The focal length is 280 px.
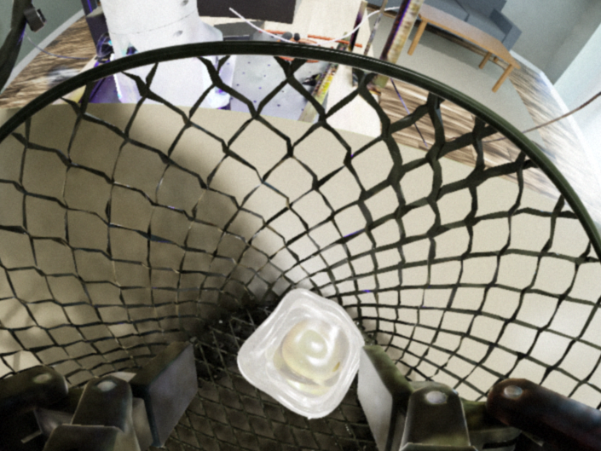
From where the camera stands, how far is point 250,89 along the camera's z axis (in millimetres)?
439

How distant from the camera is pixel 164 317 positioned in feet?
0.313

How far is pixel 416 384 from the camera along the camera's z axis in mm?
63

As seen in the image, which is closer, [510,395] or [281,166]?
[510,395]

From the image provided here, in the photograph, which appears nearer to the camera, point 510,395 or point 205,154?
point 510,395

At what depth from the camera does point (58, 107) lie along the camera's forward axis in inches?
6.51

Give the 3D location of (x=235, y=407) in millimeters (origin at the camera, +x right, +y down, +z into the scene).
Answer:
(-29, 84, 107)

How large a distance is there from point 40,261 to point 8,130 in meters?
0.142

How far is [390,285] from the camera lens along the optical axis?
5.68 inches

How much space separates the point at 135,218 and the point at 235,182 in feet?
0.204

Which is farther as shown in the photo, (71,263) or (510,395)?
(71,263)

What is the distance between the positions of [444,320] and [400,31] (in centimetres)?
48.1

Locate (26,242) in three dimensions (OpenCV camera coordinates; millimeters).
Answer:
(-176, 11, 118)

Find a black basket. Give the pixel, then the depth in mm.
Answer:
(473, 106), 41 mm

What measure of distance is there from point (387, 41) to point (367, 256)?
0.471 metres

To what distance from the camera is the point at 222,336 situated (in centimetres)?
12.1

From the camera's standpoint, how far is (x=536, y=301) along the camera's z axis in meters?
0.154

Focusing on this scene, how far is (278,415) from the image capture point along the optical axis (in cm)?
10.9
